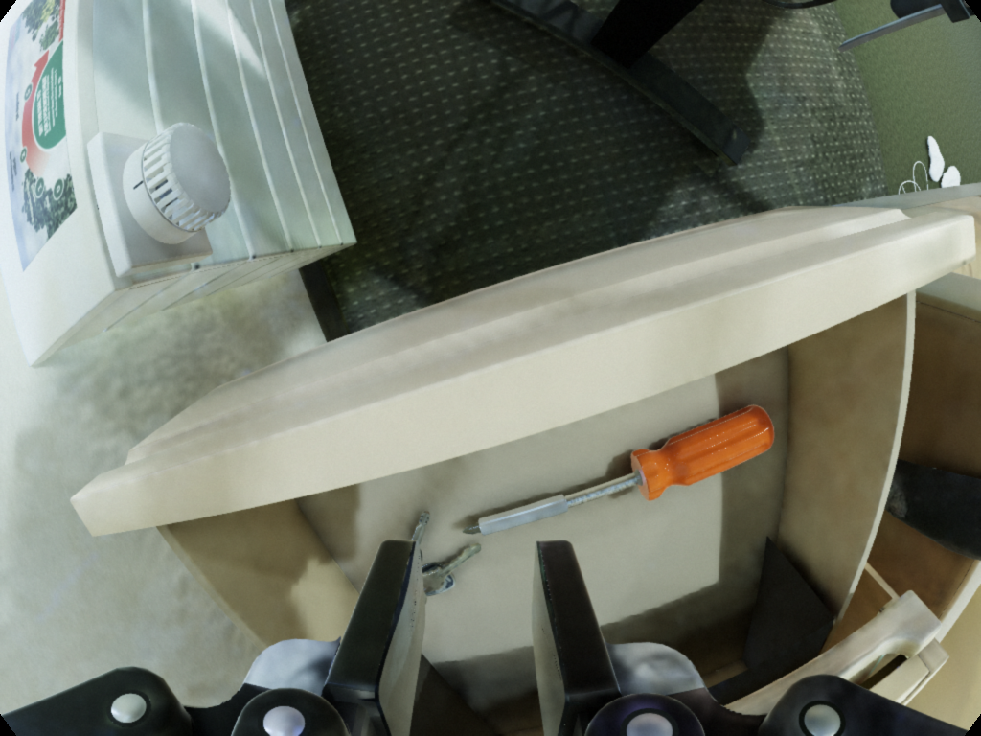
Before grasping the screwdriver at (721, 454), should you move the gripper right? yes
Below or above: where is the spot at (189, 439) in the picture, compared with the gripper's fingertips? above
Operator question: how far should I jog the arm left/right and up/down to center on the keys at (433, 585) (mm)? 34 to the left, 120 down
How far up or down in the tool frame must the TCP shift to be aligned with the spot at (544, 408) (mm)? 29 up
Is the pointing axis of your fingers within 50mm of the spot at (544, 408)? yes
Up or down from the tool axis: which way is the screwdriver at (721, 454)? down
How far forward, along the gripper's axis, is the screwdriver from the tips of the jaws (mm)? 121
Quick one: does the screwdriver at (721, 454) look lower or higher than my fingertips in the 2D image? higher
